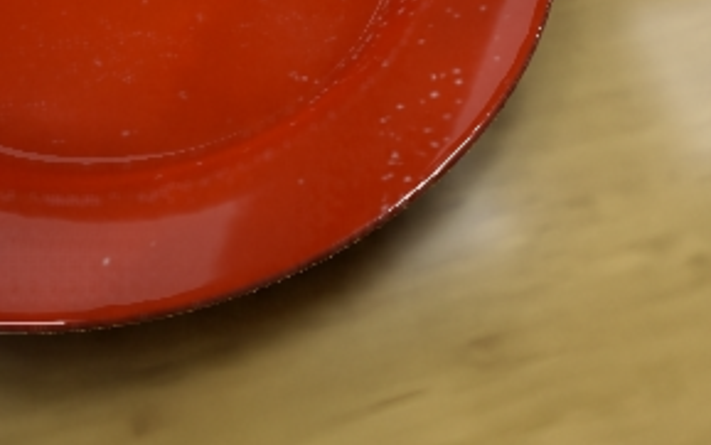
Report the depth value at the surface at x=200, y=259.
around 157 millimeters
Camera-to-surface at x=178, y=293 range?
around 153 millimeters
Please tell me the depth of the surface at x=677, y=406 as seen from the camera.
around 170 millimeters
Estimate the camera's range to the surface at x=45, y=156.
around 186 millimeters
Not the pixel distance, the real one: how far is the surface at x=45, y=156 from the surface at x=124, y=161?
around 20 millimeters
In this photo, does the surface at x=559, y=323 lie less than 300 millimeters from the point the shot was taken from? Return a boolean.
true
How far apart, point to point, are the surface at x=200, y=259 and the surface at x=355, y=409?
around 51 millimeters
What's the distance from my viewpoint to the surface at x=355, y=409?
around 169 millimeters
